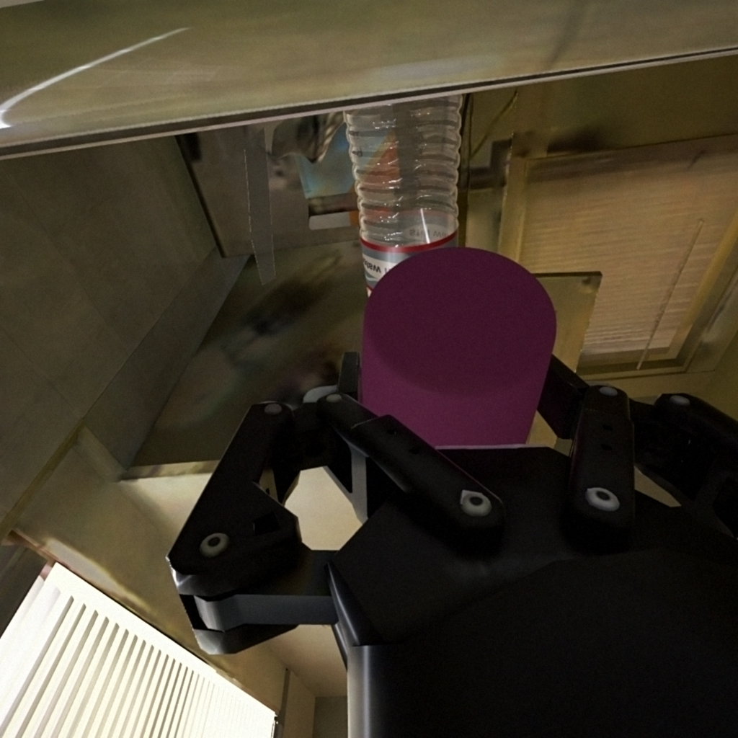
Prompt: How far off is pixel column 344, row 491 from whoever took this picture, in meters? No need to be exact.
Response: 0.12

Prompt: please estimate depth for pixel column 576, row 711
Use meters. No need to be exact.
Response: 0.03

Prompt: Estimate the distance from the camera to pixel column 342, row 729. Use meters. No need to be exact.
Response: 1.15

Prompt: From where this photo was taken, how far away is pixel column 383, row 435, in meters? No need to be exact.
Response: 0.09

Prompt: Does pixel column 412, row 541 fall at a range of less than 0.042 m from the camera? Return a boolean.
Response: False

Prompt: What distance separates pixel column 284, row 574 from the camera, in meters? No need to be exact.
Response: 0.08

Prompt: Where along the depth axis is pixel column 589, row 528, counting from the camera, in meters? No need to be exact.
Response: 0.07

